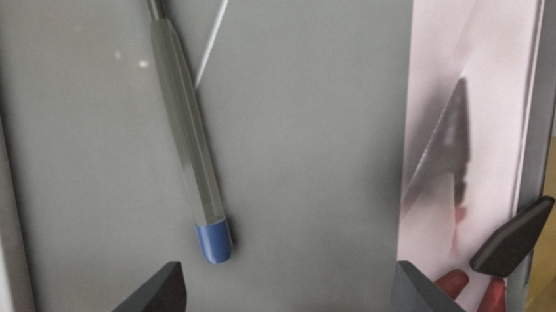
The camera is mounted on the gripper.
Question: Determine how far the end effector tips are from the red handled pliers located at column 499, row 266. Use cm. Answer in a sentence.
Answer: Measured at the fingertips, my distance to the red handled pliers located at column 499, row 266 is 11.1 cm.

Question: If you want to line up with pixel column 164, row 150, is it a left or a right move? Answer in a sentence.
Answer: To grasp pixel column 164, row 150, the jaws have to slide left.

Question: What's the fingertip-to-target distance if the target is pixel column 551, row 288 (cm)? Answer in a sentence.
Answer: The Euclidean distance from the gripper fingertips to pixel column 551, row 288 is 40.1 cm.

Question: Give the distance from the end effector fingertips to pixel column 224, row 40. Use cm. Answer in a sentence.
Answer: The separation between the fingertips and pixel column 224, row 40 measures 9.7 cm.

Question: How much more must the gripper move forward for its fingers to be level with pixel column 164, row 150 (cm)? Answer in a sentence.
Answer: The approach depth from the fingertips to pixel column 164, row 150 is about 7.0 cm.

